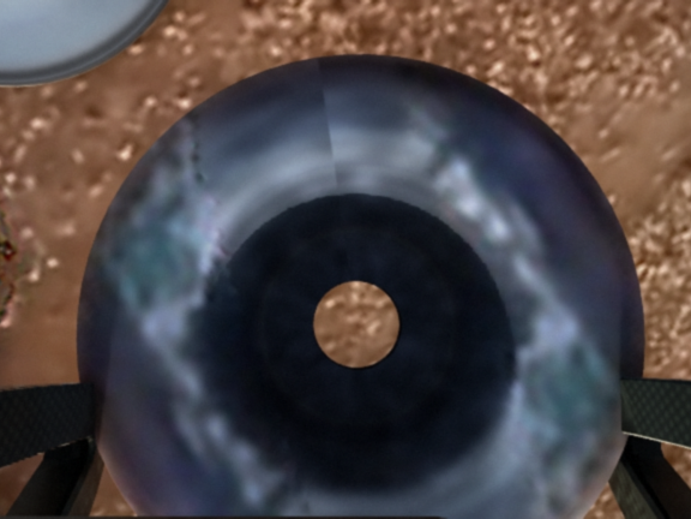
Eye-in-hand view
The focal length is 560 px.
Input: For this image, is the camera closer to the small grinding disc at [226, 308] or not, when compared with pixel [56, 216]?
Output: yes
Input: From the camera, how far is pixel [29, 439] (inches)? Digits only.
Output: 2.7
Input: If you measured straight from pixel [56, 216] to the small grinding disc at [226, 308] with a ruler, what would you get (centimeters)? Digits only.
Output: 8.2
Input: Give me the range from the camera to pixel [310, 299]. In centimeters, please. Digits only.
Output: 9.9
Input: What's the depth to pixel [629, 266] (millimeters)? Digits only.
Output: 96
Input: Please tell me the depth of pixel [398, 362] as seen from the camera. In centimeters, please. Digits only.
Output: 9.9
